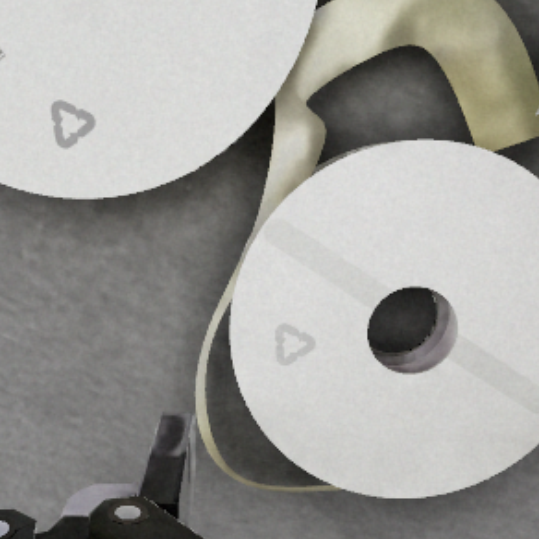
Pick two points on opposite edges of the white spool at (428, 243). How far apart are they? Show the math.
True span ≈ 11.0 cm
Edge pixels: (356, 492), (498, 5)
Span in the image = √((498 − 356)² + (492 − 5)²) = 507 px
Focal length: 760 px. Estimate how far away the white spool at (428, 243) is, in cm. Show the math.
Distance from the camera = focal length × true span / span in the image = 760 × 11.0 / 507 = 16.5 cm
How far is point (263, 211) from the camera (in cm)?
17.1
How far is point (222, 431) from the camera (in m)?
0.200
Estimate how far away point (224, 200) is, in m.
0.184
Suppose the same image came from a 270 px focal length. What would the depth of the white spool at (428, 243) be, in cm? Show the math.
Distance from the camera = focal length × true span / span in the image = 270 × 11.0 / 507 = 5.9 cm
